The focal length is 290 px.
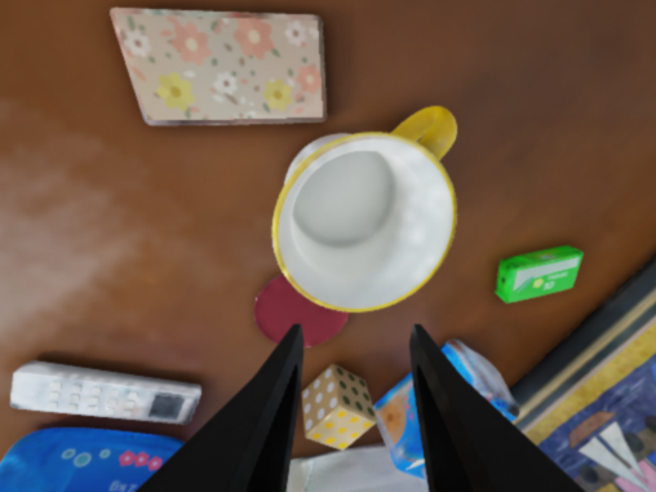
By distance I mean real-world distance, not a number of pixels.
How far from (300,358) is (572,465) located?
0.414 meters

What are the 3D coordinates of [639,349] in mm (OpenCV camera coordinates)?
(362, 119, 294)

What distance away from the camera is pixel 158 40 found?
0.169m

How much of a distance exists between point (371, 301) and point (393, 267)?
0.096ft

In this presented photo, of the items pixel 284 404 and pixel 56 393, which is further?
pixel 56 393

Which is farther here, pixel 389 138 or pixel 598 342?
pixel 598 342

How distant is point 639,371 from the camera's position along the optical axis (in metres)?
0.288

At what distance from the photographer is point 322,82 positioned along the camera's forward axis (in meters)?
0.185

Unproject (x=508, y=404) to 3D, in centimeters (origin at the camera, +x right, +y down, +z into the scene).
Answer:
(18.8, 16.4, 27.3)

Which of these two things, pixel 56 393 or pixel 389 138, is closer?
pixel 389 138

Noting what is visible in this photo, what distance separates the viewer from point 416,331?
106 mm

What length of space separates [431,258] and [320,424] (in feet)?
0.658

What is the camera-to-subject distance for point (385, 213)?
0.782 feet

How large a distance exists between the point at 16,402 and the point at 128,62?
281 mm

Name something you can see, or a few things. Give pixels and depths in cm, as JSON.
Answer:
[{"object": "white mug", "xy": [380, 251], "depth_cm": 21.7}, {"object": "floral rectangular case", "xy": [240, 74], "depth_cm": 17.9}, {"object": "beige dotted cube", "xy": [328, 402], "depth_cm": 27.7}, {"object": "green rectangular pack", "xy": [523, 273], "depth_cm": 27.0}, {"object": "white remote control", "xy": [60, 384], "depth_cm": 25.4}]

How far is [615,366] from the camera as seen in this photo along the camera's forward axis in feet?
1.003

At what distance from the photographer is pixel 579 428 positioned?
1.017 feet

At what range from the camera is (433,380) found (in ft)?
0.278
